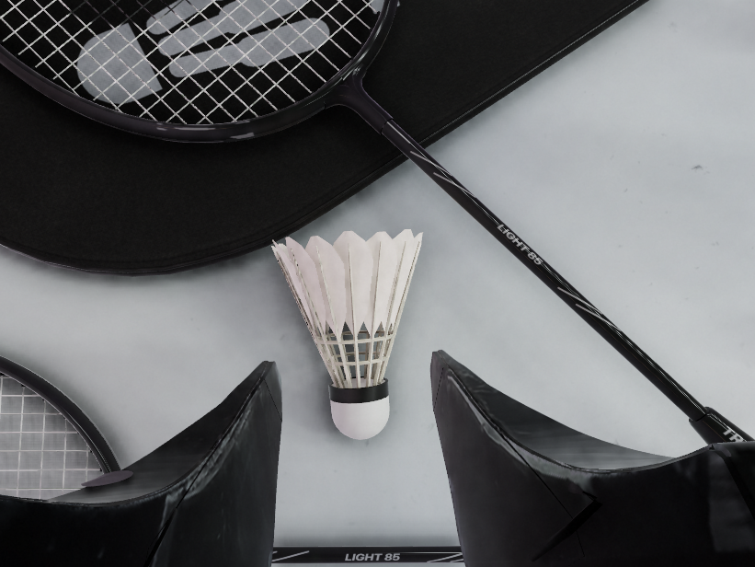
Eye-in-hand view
Give the straight-line distance between the black badminton racket at [92, 434] and the tool tip. Report lengths in meters. Number only.
=> 0.145
How much distance separates the camera from the white shuttlecock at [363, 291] in meters? Number only.
=> 0.190
Does the extended centerline of the gripper come within 0.04 m of the white shuttlecock? Return a boolean.
=> True
How far laterally do the gripper fingers have to travel to be aligned with the spot at [580, 350] in meters? Number only. Use signs: + is left.
=> -0.110
How far forward must the end effector still travel before its fingertips draw even with the spot at [580, 350] in meters? Number only.
=> 0.046
